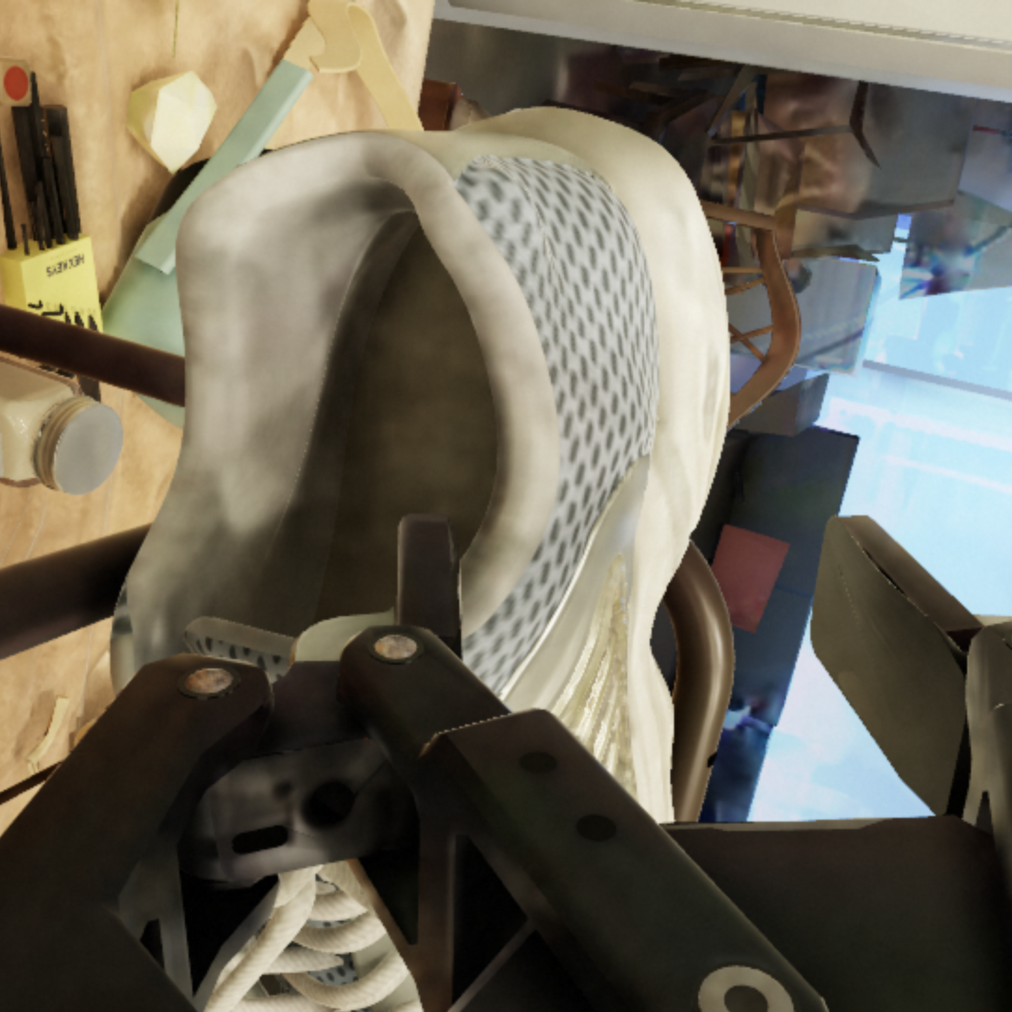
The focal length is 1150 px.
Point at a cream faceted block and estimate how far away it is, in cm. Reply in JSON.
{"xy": [176, 120], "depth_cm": 60.3}
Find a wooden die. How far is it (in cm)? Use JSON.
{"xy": [8, 77], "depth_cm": 51.0}
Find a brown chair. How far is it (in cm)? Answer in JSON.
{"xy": [773, 357], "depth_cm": 203.6}
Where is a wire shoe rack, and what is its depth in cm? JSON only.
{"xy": [19, 611], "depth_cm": 18.4}
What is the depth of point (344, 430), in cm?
24.7
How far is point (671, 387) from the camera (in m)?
0.22
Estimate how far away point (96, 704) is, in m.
0.74
